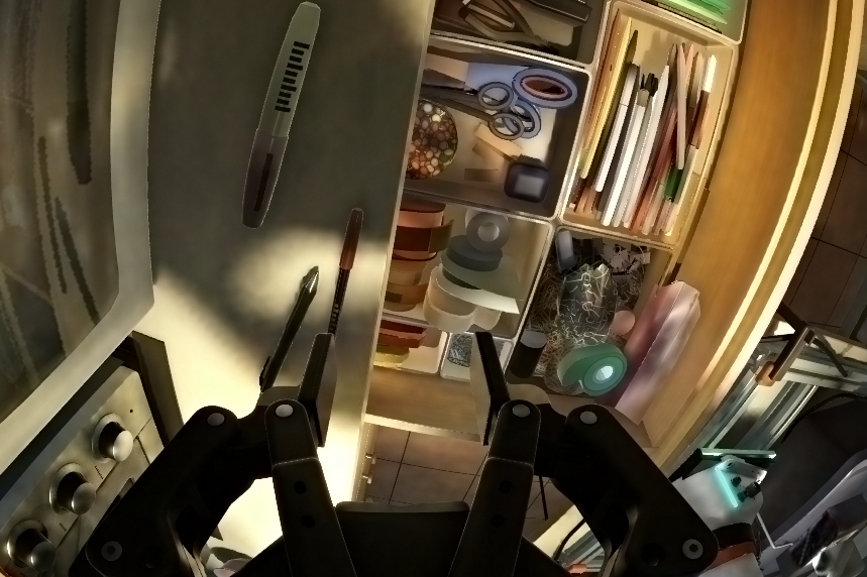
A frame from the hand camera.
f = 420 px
[request] Ignoring left-right and up-down, how far ahead of the fingers along the gripper's pointing direction is the spot at pixel x=28, y=218 in inches?
[reply] approx. 0.3 inches
[request] Ignoring left-right and up-down, how far ahead of the fingers along the gripper's pointing direction is the spot at pixel x=48, y=40 in inches?
[reply] approx. 0.8 inches
[request] Ignoring left-right and up-down, how far ahead of the fingers along the gripper's pointing direction is the spot at pixel x=141, y=439 in inches?
[reply] approx. 3.8 inches
[request] In order to align with the spot at pixel x=28, y=218, should the arm translate left or right?
[reply] left
[request] Say the move that gets the fingers lined up with the spot at pixel x=48, y=40. [inches]
[reply] 6.1 inches left, then 5.1 inches up
[request] left/right distance from the fingertips to the spot at pixel x=141, y=439
[inches]
[reply] 9.9 inches left
